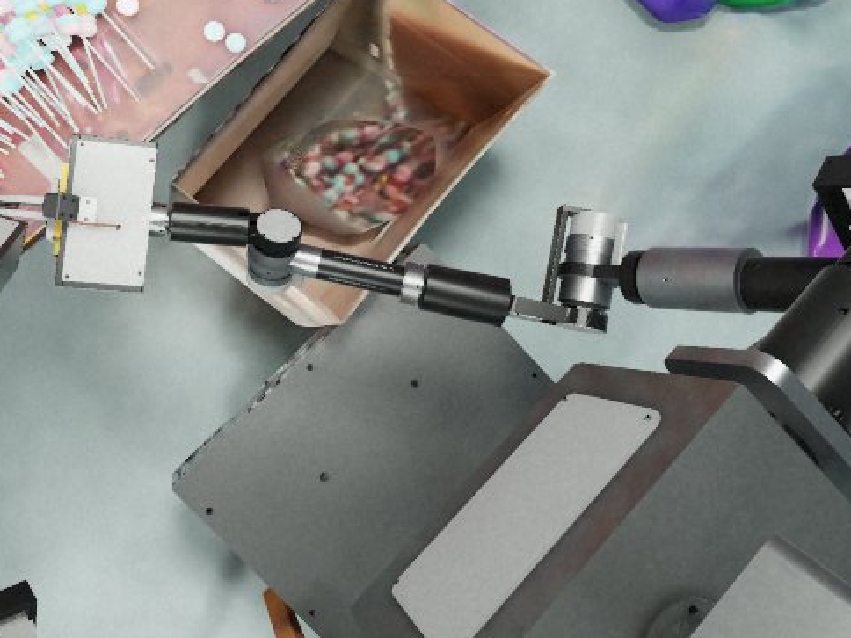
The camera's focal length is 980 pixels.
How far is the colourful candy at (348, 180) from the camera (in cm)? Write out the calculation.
True span ~ 21.0 cm
Opposite edges: (348, 119), (348, 235)
Apparent span = 235 - 119 = 116 px
Distance from the camera = focal length * true span / apparent span = 980 * 21.0 / 116 = 177.4 cm
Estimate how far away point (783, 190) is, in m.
2.070
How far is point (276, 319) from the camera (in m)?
1.777
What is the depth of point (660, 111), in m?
2.014
